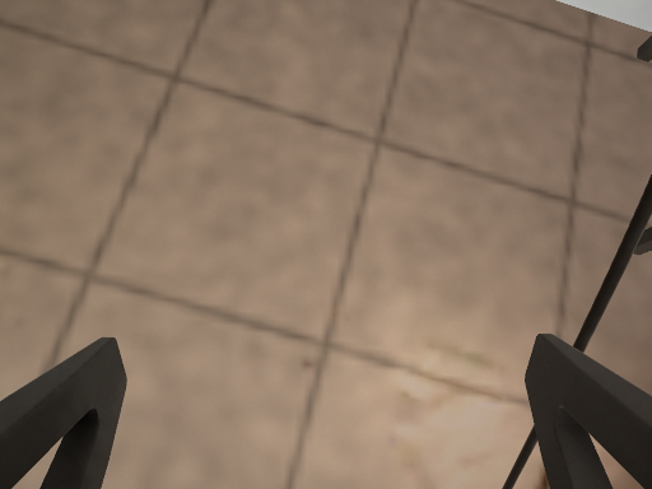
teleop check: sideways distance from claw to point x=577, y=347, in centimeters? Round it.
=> 16 centimeters to the right
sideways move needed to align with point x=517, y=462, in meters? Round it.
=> 0.16 meters to the right
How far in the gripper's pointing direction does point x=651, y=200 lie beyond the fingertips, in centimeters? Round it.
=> 15 centimeters
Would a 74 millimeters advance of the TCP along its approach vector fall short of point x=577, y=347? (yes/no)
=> yes
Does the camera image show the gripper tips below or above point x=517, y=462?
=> above
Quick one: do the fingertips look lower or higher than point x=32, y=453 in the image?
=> higher
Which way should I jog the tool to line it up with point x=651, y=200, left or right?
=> right
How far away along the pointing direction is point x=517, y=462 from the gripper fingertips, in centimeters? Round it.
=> 20 centimeters
